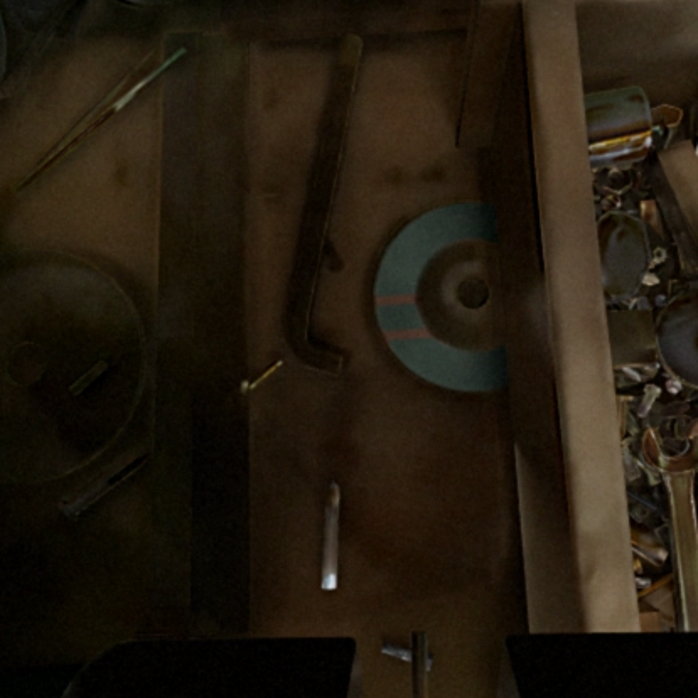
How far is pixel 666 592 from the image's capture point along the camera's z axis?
272 millimetres

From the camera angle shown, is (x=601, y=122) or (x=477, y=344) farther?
(x=477, y=344)

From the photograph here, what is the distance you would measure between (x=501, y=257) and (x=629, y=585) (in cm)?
17.0

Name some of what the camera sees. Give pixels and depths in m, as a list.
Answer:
- translucent round disc (5, 299): 0.354 m
- long flat dark bar (193, 248): 0.352 m
- open end wrench (678, 483): 0.270 m

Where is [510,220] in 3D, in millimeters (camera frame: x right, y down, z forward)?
(70, -56, 281)

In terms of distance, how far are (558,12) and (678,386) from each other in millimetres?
166

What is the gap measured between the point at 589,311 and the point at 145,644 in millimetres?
185

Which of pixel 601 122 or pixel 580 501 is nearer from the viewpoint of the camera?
pixel 580 501

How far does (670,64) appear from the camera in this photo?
0.888 feet

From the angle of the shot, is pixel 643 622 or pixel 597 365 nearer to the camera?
pixel 597 365

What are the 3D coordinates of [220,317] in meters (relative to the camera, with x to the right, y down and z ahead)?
(-0.064, -0.016, 0.344)

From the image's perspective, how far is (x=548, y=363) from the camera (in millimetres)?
214

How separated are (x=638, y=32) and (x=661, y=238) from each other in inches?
3.40

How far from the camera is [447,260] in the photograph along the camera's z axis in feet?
1.09

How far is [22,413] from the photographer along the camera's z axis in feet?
1.13

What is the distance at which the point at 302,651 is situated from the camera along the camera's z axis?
4.8cm

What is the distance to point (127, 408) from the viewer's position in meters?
0.34

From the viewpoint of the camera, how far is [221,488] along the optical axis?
33.0 centimetres
